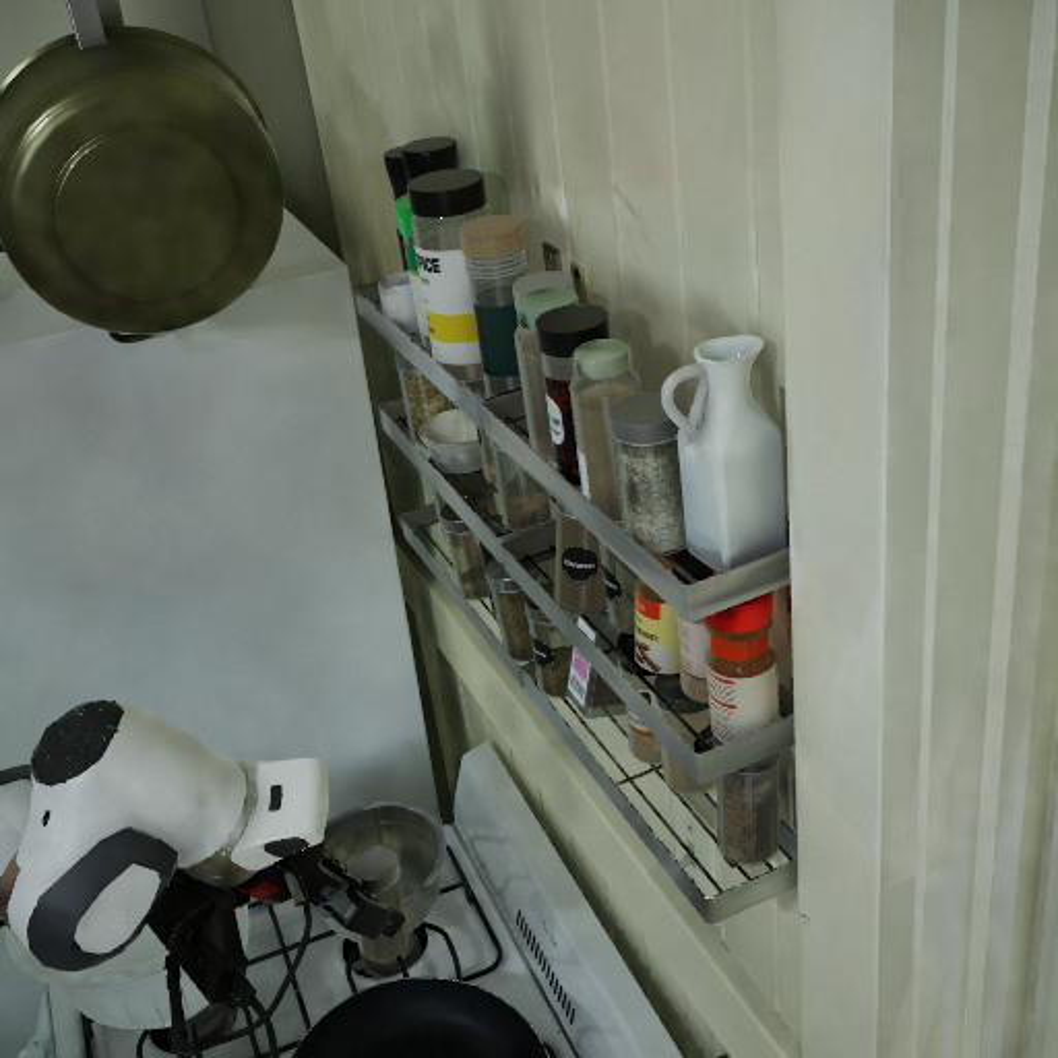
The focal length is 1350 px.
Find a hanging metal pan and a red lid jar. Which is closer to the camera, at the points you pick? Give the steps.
Hanging metal pan: pixel (106, 238), depth ≈ 108.7 cm
Red lid jar: pixel (751, 670), depth ≈ 83.5 cm
Compare the depths: 83.5 < 108.7
Closer to the camera: red lid jar
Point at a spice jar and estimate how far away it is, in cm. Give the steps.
Position in the image: (736, 811)
Edge pixels: (717, 814), (779, 814)
Apparent size = 779 - 717 = 62 px
Actual size ≈ 4.2 cm
Depth = focal length * actual size / apparent size = 1350 * 4.2 / 62 = 91.5 cm
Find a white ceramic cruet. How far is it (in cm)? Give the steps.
Position in the image: (722, 509)
Edge pixels: (680, 462), (782, 444)
Apparent size = sqrt((782 - 680)^2 + (462 - 444)^2) = 104 px
Actual size ≈ 6.1 cm
Depth = focal length * actual size / apparent size = 1350 * 6.1 / 104 = 79.2 cm
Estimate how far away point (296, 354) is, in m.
1.424
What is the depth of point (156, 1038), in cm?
157.7
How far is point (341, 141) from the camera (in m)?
1.479
